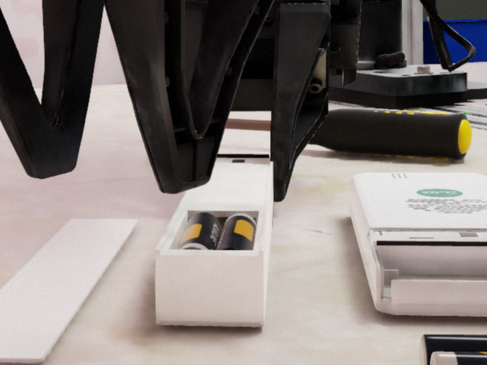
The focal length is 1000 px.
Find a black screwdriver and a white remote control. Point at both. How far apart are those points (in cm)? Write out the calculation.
Black screwdriver: pixel (409, 142), depth: about 51.8 cm
White remote control: pixel (465, 249), depth: about 28.4 cm
Gap across the image: about 3.9 cm
Depth gap = 51.8 - 28.4 = 23.4 cm
Distance = sqrt(gap across the image^2 + depth gap^2) = sqrt(3.9^2 + 23.4^2) = 23.7 cm
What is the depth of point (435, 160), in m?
0.522
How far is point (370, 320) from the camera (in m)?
0.264
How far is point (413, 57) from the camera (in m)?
1.251
